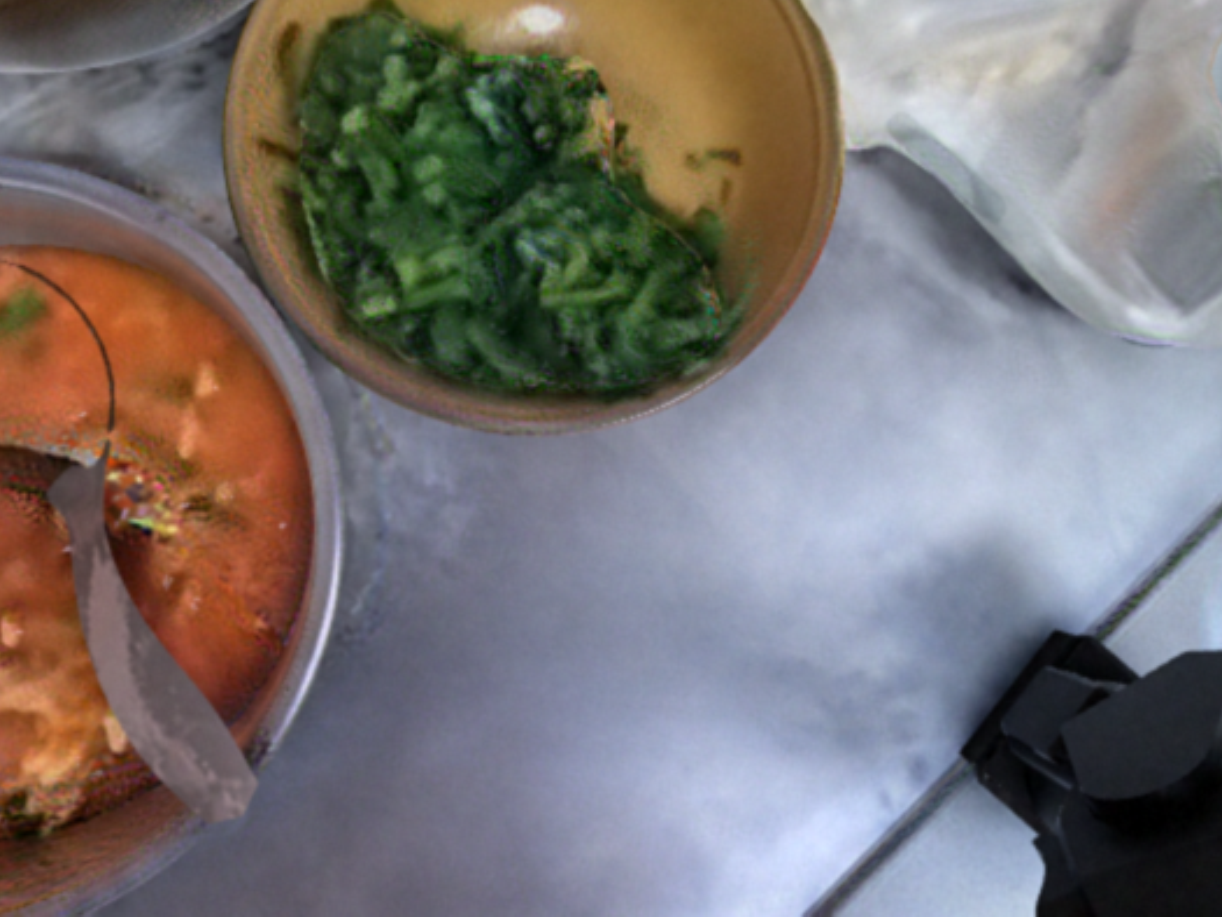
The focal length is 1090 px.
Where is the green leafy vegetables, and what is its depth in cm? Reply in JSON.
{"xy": [559, 313], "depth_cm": 33.6}
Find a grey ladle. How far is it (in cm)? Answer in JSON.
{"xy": [143, 683], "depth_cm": 31.5}
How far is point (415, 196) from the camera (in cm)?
34.6
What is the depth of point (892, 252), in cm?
41.7
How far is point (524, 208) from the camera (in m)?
0.350
